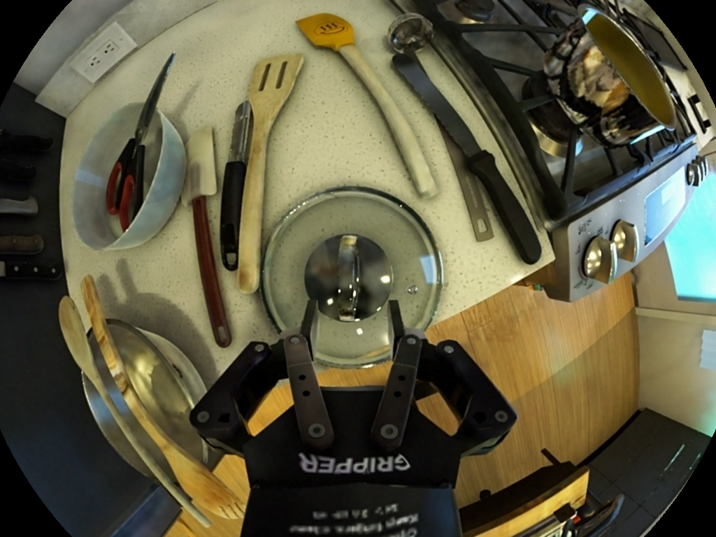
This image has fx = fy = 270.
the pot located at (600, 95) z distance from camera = 5.9 inches
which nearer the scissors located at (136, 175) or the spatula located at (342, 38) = the scissors
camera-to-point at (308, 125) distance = 10.3 inches
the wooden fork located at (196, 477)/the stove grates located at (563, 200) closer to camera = the wooden fork
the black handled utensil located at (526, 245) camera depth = 9.5 inches
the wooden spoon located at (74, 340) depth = 6.9 inches
